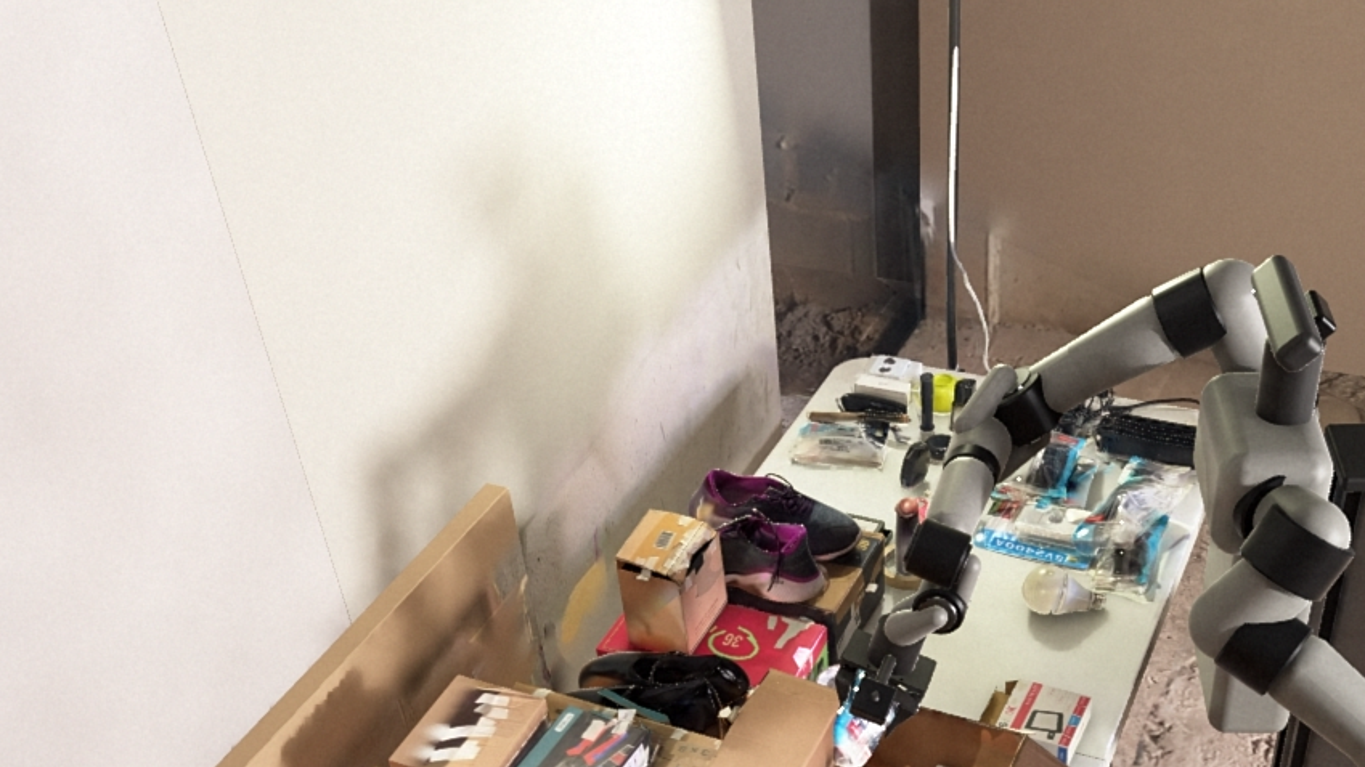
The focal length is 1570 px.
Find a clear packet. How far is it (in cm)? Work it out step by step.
Location: (808, 445)
Endpoints: (793, 444), (886, 448)
Size in pixels = √((886 - 793)² + (448 - 444)²) = 93 px
Physical size ≈ 16.0 cm
Distance from the camera = focal length · physical size / size in pixels = 1570 · 16.0 / 93 = 270.1 cm
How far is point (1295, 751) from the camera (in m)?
1.949
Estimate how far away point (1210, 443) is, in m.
1.708
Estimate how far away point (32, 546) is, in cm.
157.1
